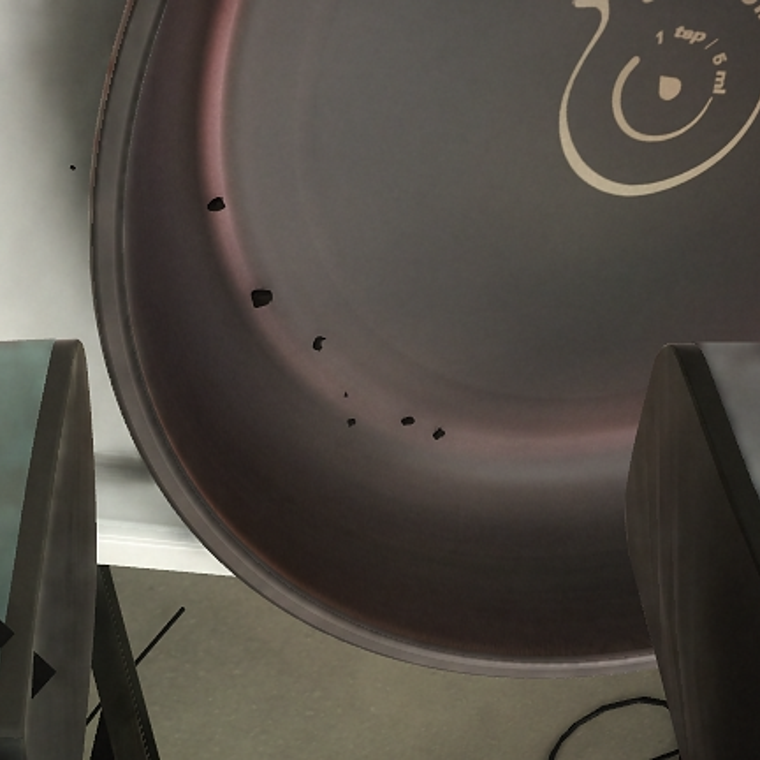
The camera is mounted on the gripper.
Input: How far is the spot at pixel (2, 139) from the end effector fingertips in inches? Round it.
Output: About 10 inches
